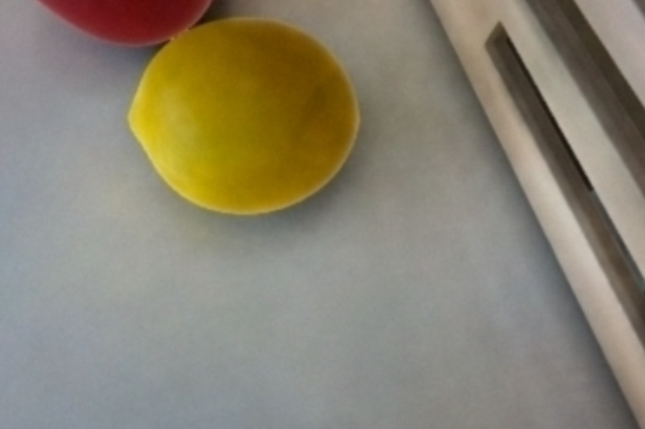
Side to side, the width of the yellow lemon is about 5 centimeters.
From where the picture was taken, the yellow lemon is about 7 centimeters away.
